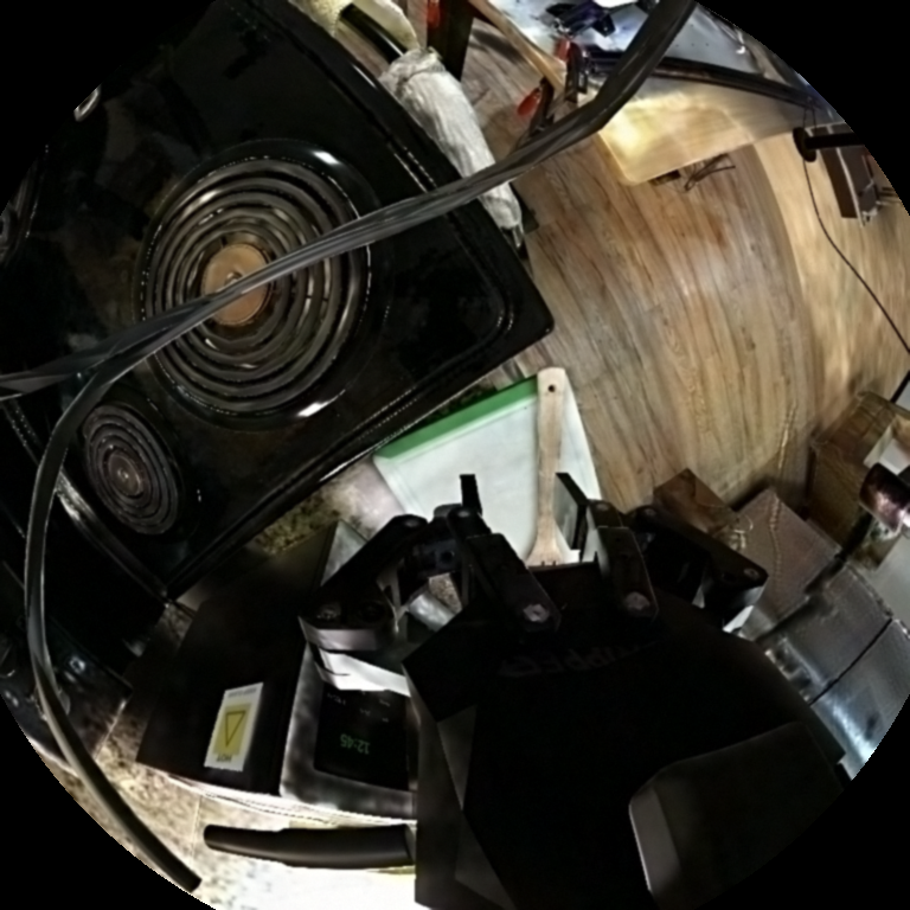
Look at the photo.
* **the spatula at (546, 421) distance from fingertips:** 16.8 centimeters
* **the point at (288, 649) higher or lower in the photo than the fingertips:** lower
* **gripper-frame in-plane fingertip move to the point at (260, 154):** 16.6 centimeters left, 22.4 centimeters up
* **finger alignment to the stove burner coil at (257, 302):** 16.5 centimeters left, 10.6 centimeters up
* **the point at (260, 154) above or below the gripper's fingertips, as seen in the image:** above
